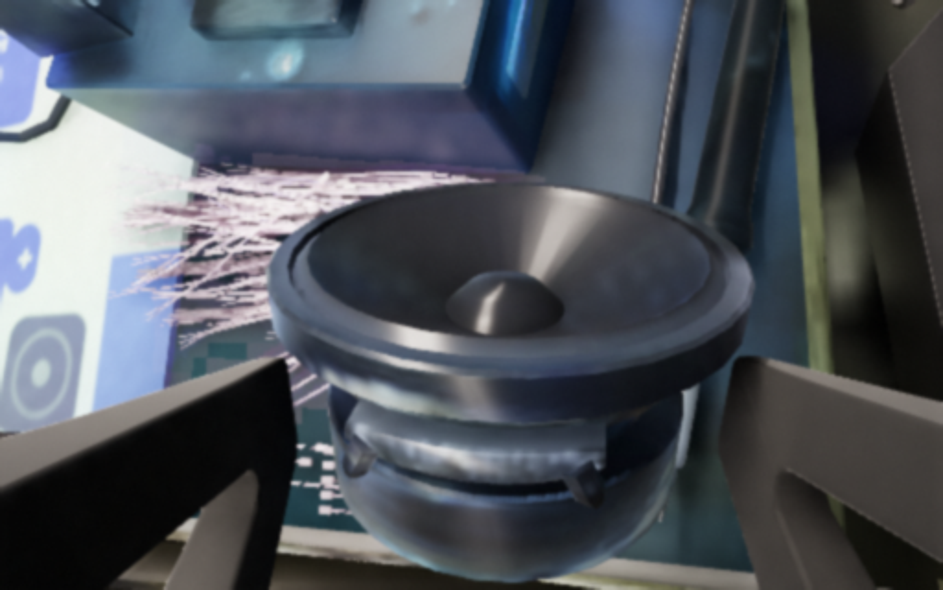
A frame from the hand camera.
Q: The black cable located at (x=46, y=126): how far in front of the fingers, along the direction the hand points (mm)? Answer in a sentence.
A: The axial distance from the jaws to the black cable located at (x=46, y=126) is 314mm.
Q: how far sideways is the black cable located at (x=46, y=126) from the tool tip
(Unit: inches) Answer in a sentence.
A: The arm's lateral step to align the jaws with the black cable located at (x=46, y=126) is 9.9in left.
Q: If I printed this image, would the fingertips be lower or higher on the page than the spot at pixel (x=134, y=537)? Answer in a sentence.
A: In the image, the fingertips appear higher than the spot at pixel (x=134, y=537).
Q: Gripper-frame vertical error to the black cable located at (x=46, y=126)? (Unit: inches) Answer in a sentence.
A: In the gripper frame, the vertical correction needed to align with the black cable located at (x=46, y=126) is 0.8in down.
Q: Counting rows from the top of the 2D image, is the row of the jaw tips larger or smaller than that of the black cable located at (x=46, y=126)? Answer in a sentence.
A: The row number is larger for the jaw tips.
